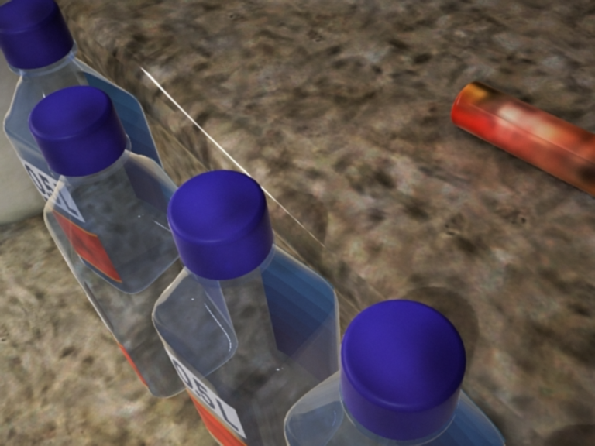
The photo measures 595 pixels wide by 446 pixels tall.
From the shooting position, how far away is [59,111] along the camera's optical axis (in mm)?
215

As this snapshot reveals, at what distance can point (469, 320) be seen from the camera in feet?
0.71

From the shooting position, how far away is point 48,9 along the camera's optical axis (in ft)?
0.86

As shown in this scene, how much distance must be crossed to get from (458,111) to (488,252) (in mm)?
69

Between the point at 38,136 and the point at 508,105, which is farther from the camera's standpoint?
the point at 508,105

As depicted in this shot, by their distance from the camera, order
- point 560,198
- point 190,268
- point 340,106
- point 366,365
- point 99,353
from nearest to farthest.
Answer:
point 366,365 → point 190,268 → point 560,198 → point 340,106 → point 99,353

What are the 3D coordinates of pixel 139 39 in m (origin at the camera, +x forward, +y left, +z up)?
(0.351, 0.093, 0.107)

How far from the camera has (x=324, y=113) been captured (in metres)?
0.30

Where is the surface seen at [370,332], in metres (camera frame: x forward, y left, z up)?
(0.149, -0.018, -0.027)

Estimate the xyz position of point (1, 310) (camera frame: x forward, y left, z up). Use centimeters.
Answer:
(37.9, 18.7, -5.5)

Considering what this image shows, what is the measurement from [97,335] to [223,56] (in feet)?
0.60

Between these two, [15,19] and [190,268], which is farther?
[15,19]

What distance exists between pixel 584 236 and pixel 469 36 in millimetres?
142

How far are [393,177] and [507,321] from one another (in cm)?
8.1

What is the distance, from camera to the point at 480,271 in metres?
0.23

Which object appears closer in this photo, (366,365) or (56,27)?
(366,365)

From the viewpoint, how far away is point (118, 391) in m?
0.34

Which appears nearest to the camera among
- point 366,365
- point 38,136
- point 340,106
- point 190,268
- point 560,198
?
point 366,365

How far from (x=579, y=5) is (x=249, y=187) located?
25.9cm

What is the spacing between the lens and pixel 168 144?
390mm

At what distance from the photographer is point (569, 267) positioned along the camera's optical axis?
228mm

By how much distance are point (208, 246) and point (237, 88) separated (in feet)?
0.53

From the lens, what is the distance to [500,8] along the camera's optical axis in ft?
1.12
